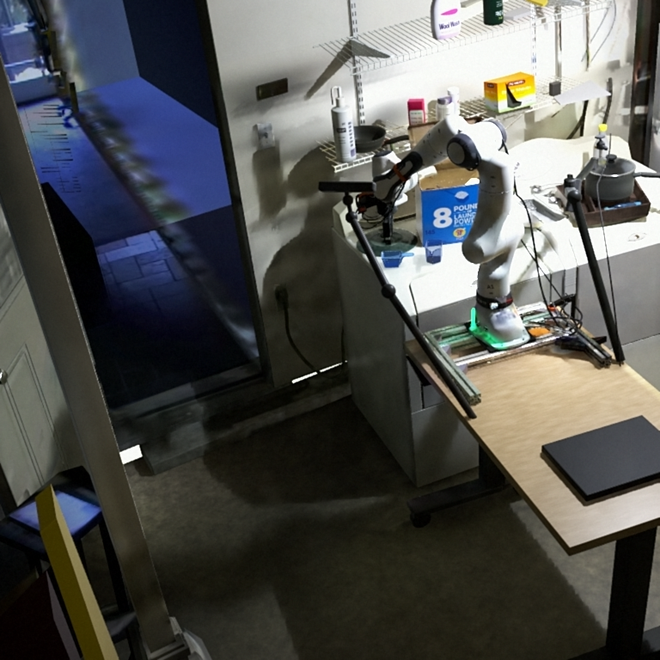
Q1. Straight-line distance, the white pump bottle seen at (342, 124) to the black frying pan seen at (369, 142)? Reply in plain English.
A1. About 0.5 ft apart.

Q2. What distance separates pixel (213, 614) from the camera? Reply in plain English.
A2. Looks like 10.9 ft.

Q3. The gray pot seen at (607, 192) — depth? Reply in plain English.
A3. Looks like 11.7 ft.

Q4. I want to know how far the yellow box seen at (511, 87) is from the camera. Reply in plain English.
A4. Approximately 12.4 ft.

Q5. Depth reading at the black frying pan seen at (369, 142)? Reply in plain English.
A5. The camera is 11.8 ft from the black frying pan seen at (369, 142).

Q6. Pixel (509, 337) is how far from the camera? Reply in plain English.
A6. I'd say 10.0 ft.

